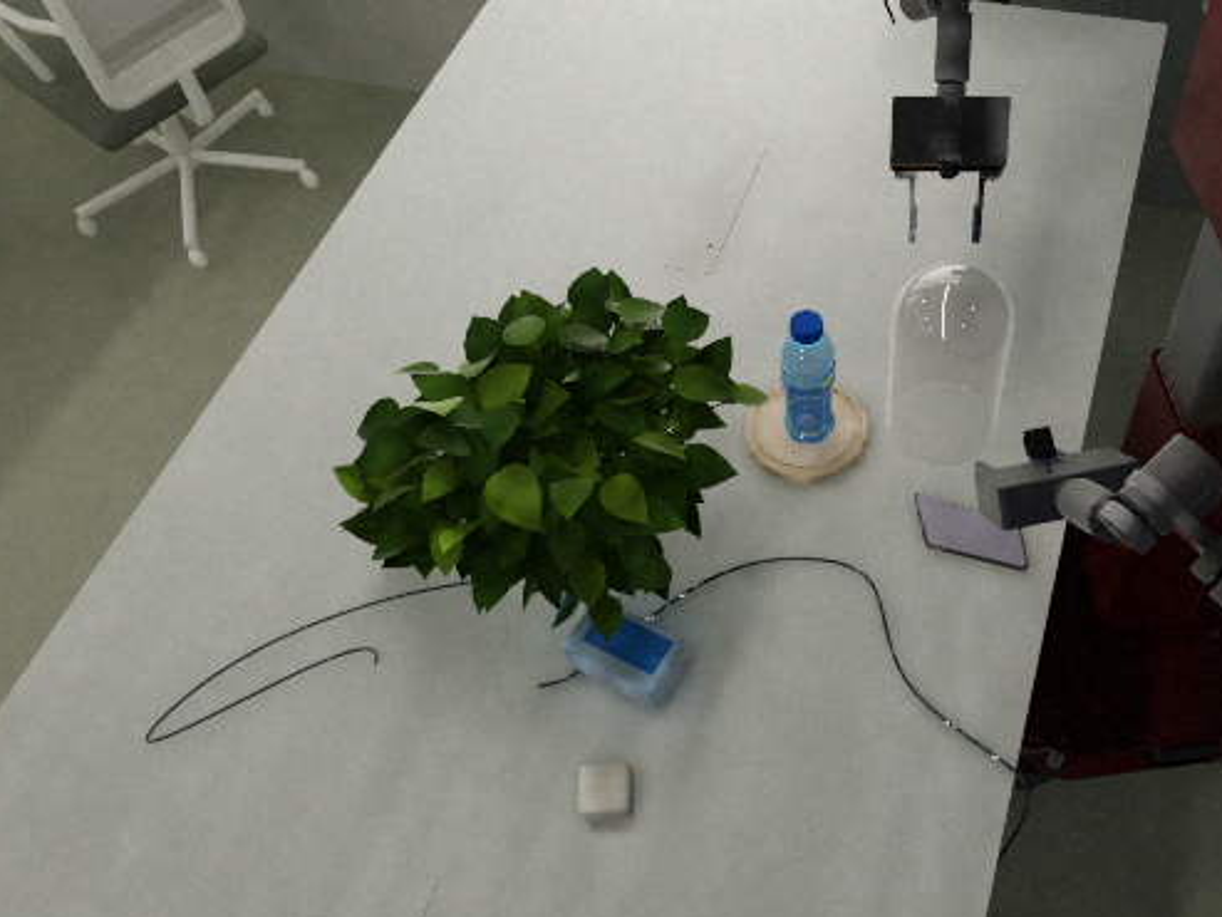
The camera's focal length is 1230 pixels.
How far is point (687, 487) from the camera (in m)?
1.39
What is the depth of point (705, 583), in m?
1.55
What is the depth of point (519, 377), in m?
1.38
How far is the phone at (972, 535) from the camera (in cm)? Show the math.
Physical span ~ 14.2 cm
Edges: (917, 517), (1026, 553)
Apparent span = sqrt((1026 - 917)**2 + (553 - 517)**2) = 115 px
Distance = focal length * physical span / apparent span = 1230 * 14.2 / 115 = 151.9 cm
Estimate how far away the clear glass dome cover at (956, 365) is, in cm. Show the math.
Physical span ~ 14.2 cm
Edges: (890, 358), (1005, 371)
Apparent span = sqrt((1005 - 890)**2 + (371 - 358)**2) = 116 px
Distance = focal length * physical span / apparent span = 1230 * 14.2 / 116 = 150.6 cm
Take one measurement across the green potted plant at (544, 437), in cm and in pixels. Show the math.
Physical span ~ 40.4 cm
Edges: (413, 364), (701, 525)
Apparent span = sqrt((701 - 413)**2 + (525 - 364)**2) = 330 px
